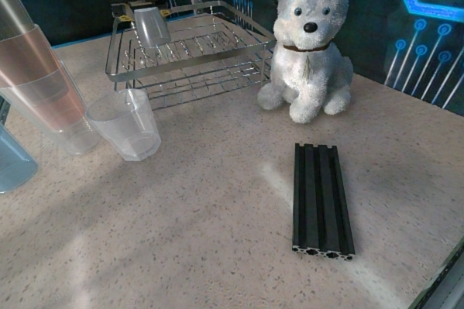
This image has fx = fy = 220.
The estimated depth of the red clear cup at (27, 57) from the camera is 27 cm.
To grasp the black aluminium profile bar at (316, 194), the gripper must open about 6 cm.
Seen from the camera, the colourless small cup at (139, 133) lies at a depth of 32 cm.
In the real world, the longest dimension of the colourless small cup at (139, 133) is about 11 cm.
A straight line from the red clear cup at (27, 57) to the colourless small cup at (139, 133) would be 15 cm long.
